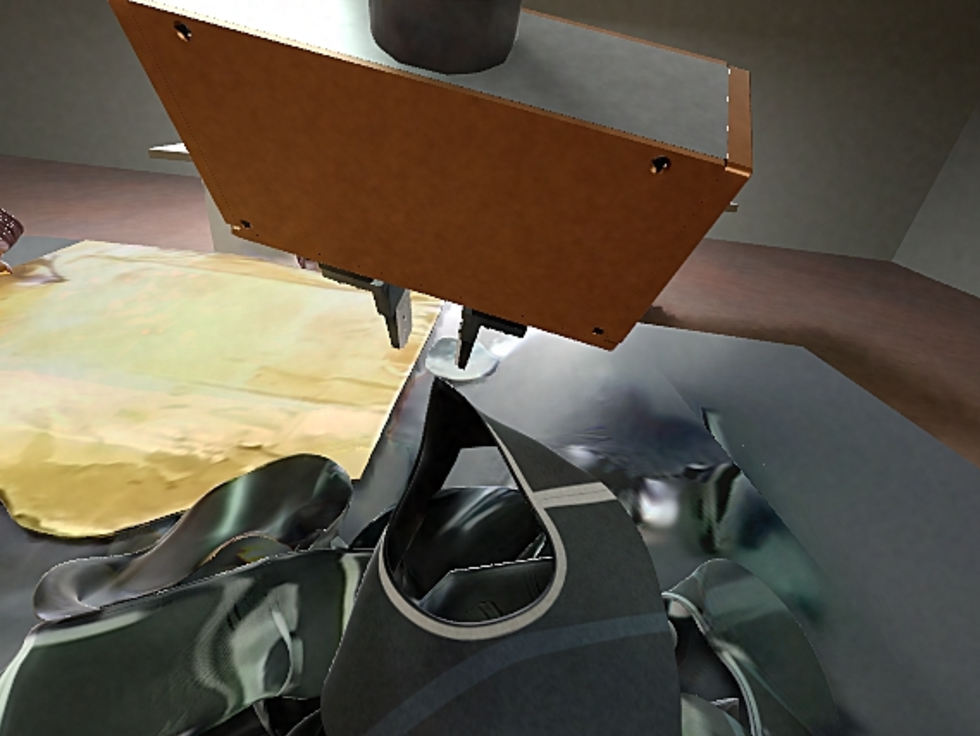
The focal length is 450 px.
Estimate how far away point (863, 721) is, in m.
0.318
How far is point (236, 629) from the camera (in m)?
0.249
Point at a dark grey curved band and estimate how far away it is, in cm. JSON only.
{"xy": [500, 723], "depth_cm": 17.9}
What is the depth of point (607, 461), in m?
0.536
